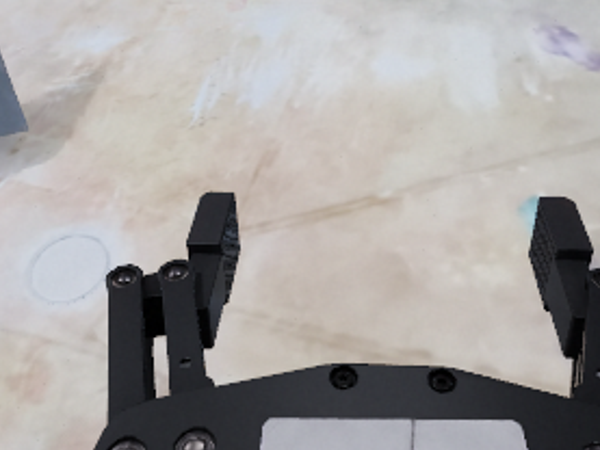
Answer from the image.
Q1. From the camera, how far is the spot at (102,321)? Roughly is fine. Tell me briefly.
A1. It's about 0.43 meters away.

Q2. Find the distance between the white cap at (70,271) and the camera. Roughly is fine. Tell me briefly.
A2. Estimated at 0.45 meters.

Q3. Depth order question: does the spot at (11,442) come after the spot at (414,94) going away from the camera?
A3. No.

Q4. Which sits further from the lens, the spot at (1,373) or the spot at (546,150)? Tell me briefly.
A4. The spot at (546,150), I'd say.

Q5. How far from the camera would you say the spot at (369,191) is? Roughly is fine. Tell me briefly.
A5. Somewhere near 0.47 meters.

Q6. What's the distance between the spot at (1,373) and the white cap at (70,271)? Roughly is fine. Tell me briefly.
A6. roughly 0.07 meters

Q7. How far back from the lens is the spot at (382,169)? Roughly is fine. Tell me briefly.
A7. 0.48 meters from the camera.

